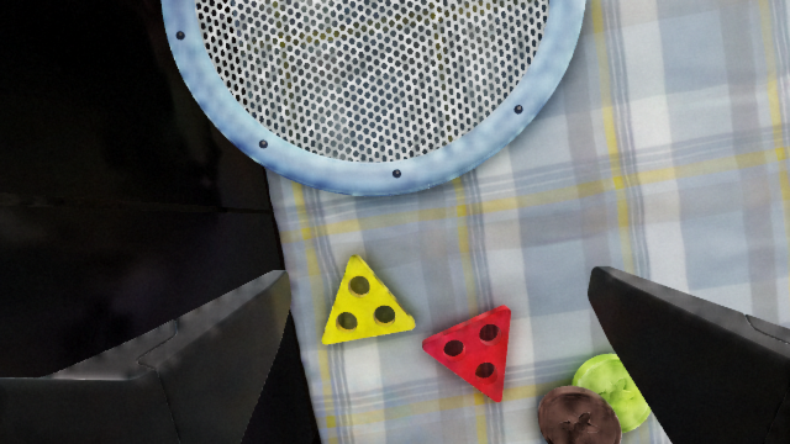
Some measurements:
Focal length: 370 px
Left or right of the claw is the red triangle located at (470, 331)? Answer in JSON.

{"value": "right"}

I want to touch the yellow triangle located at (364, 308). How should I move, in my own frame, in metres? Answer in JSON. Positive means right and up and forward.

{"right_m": -0.031, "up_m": -0.063, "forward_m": 0.081}

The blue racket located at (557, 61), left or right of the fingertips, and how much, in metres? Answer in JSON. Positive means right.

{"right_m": 0.070}

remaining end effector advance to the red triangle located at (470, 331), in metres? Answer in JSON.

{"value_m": 0.076}

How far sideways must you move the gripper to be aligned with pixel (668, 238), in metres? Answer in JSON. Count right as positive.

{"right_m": 0.140}

